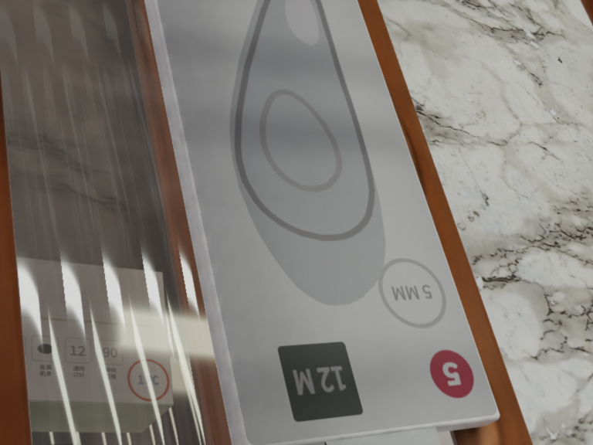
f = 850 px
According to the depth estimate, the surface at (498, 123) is 23 in from the camera.
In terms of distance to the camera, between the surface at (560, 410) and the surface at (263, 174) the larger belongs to the surface at (560, 410).
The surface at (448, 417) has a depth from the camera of 8 in.
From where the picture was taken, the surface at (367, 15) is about 11 in away.
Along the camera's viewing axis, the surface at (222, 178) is 8 in out.
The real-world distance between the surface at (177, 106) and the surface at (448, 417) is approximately 4 in.
